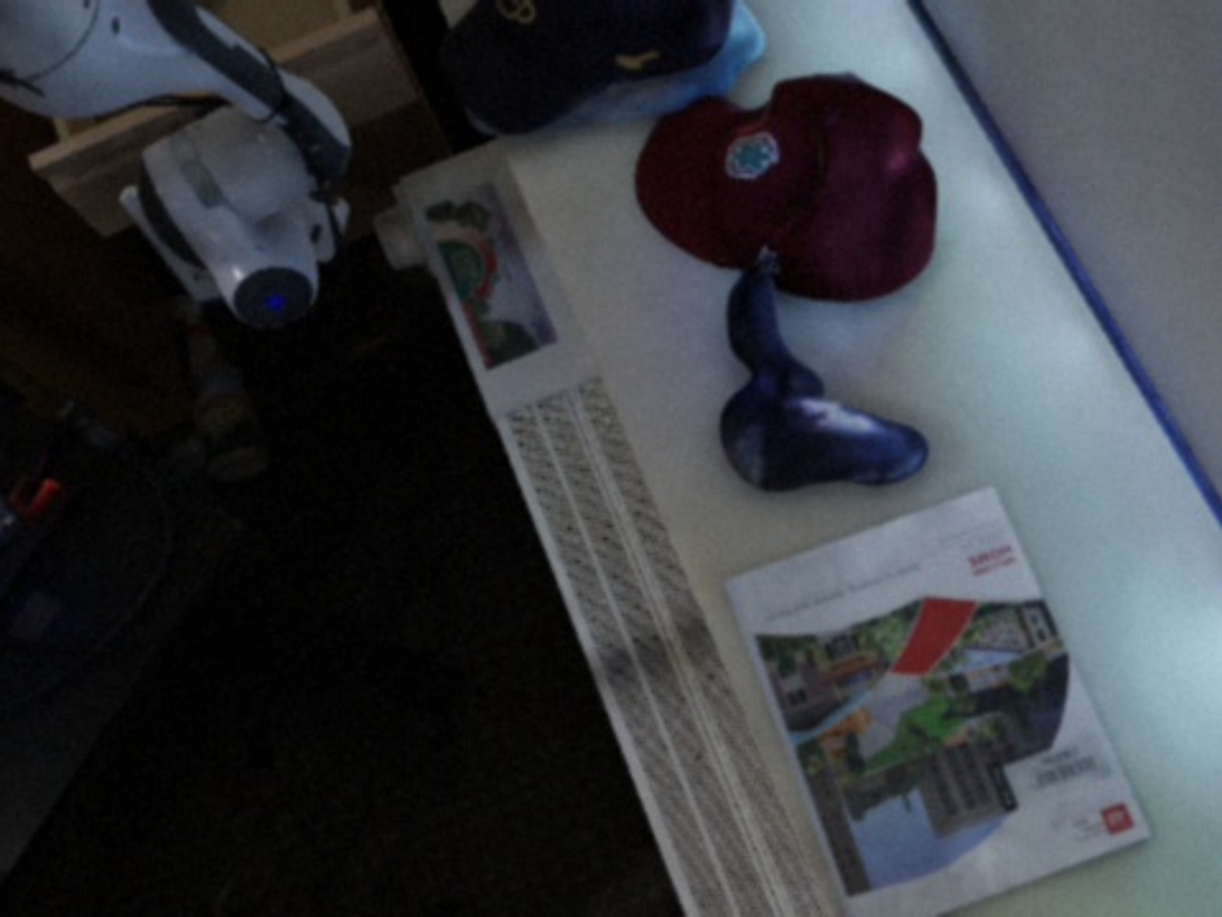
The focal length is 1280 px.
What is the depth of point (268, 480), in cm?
190.5
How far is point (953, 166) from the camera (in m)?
1.112
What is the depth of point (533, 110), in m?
1.121
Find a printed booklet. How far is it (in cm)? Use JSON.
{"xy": [978, 734], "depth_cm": 94.0}
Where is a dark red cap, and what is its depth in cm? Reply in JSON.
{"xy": [787, 187], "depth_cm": 106.3}
